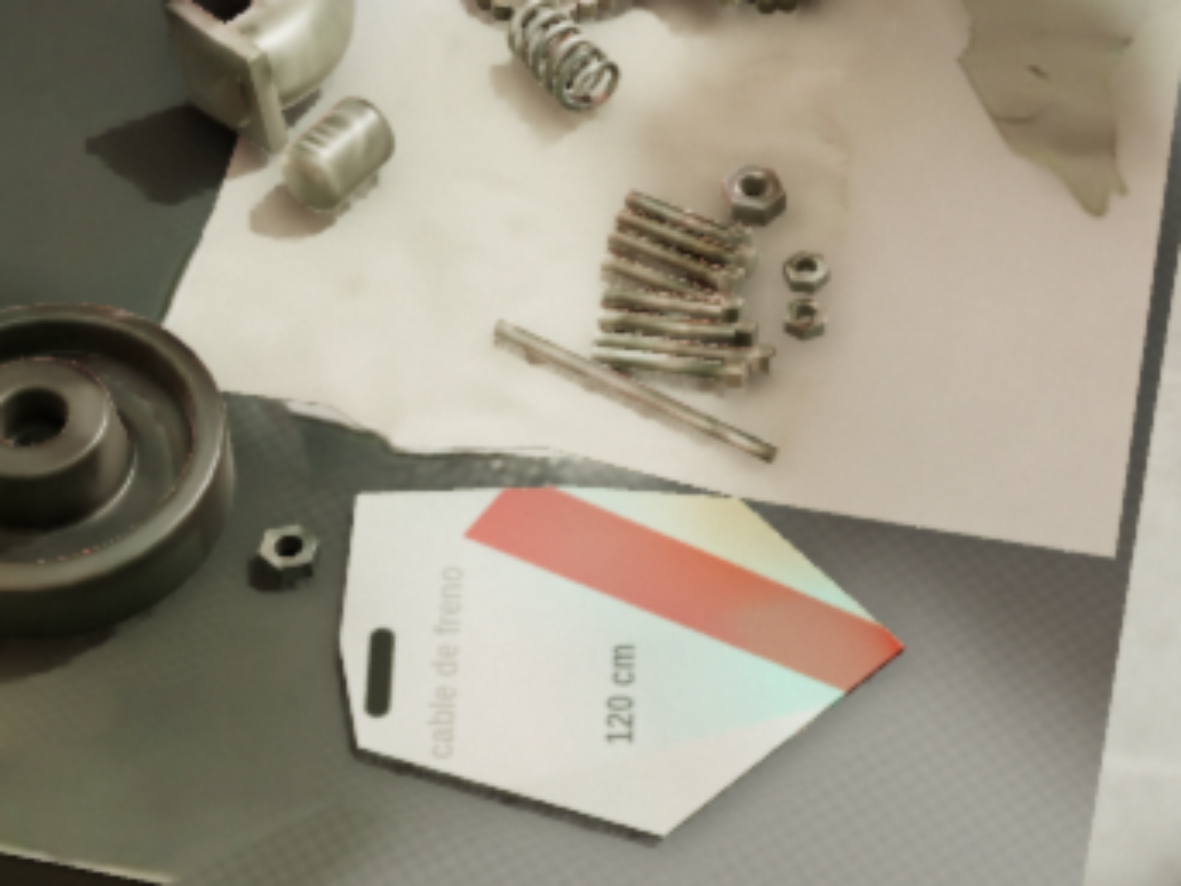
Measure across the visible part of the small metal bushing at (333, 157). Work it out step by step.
True size ≈ 3.5 cm
Endpoints: (292, 195), (382, 113)
Apparent size = sqrt((382 - 292)^2 + (195 - 113)^2) = 122 px
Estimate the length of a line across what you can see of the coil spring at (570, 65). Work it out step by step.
True size ≈ 3.7 cm
Endpoints: (515, 10), (604, 99)
Apparent size = sqrt((604 - 515)^2 + (99 - 10)^2) = 126 px
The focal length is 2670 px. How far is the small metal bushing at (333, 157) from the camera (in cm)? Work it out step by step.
Distance from the camera = focal length * true size / apparent size = 2670 * 3.5 / 122 = 76.6 cm
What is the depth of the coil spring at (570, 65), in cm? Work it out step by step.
Distance from the camera = focal length * true size / apparent size = 2670 * 3.7 / 126 = 78.4 cm
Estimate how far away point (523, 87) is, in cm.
79.8
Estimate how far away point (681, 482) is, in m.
0.711
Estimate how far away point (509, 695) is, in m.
0.666
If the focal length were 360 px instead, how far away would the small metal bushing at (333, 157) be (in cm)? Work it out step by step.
Distance from the camera = focal length * true size / apparent size = 360 * 3.5 / 122 = 10.3 cm
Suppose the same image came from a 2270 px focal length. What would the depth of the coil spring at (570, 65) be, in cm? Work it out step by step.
Distance from the camera = focal length * true size / apparent size = 2270 * 3.7 / 126 = 66.7 cm
